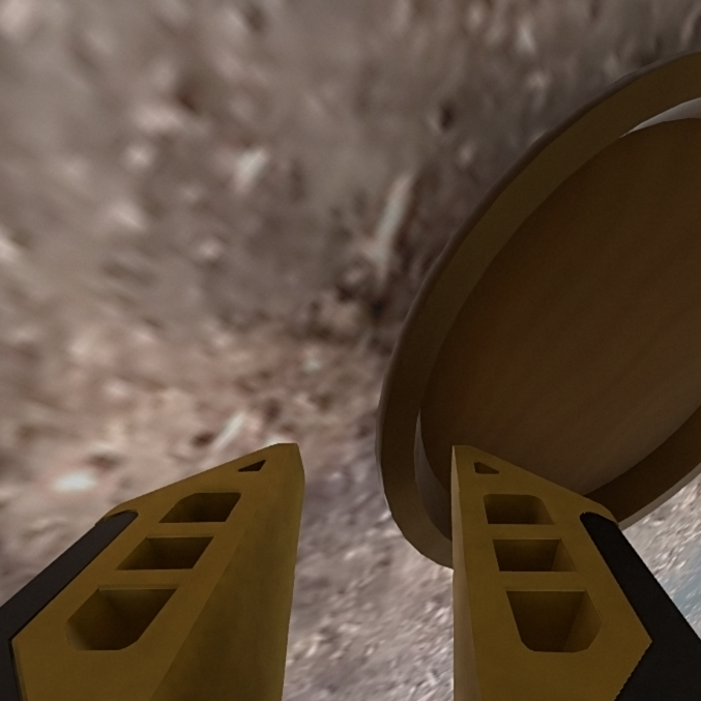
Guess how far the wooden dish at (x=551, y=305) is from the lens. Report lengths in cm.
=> 11.4
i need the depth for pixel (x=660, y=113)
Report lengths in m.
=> 0.078
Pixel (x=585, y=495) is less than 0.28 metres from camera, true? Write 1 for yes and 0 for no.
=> 1
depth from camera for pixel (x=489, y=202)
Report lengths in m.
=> 0.079
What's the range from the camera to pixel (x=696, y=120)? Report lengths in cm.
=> 9.5
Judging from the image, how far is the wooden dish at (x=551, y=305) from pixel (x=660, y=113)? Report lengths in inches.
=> 1.9
